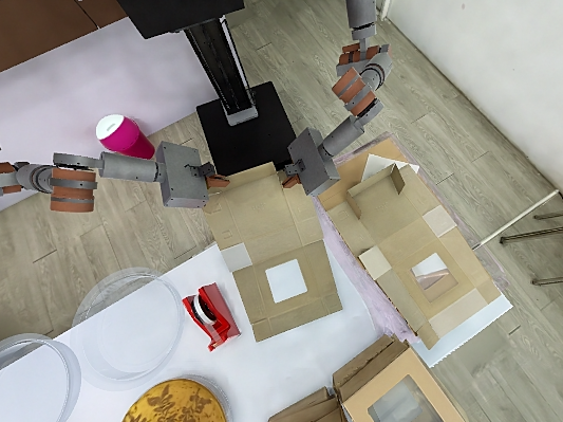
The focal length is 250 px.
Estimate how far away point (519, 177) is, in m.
1.691
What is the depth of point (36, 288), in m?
1.562
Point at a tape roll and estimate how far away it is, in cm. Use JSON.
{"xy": [199, 308], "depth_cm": 62.8}
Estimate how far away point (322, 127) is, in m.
1.835
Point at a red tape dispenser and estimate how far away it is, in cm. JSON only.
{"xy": [226, 330], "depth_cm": 66.8}
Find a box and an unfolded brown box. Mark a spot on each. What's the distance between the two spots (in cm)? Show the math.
Box: at (369, 354), depth ≈ 57.1 cm
Unfolded brown box: at (395, 213), depth ≈ 74.5 cm
Offset across the image ≈ 34.3 cm
Depth offset = 74.5 - 57.1 = 17.4 cm
Distance = √(offset across the image² + depth offset²) = √(34.3² + 17.4²) = 38.5 cm
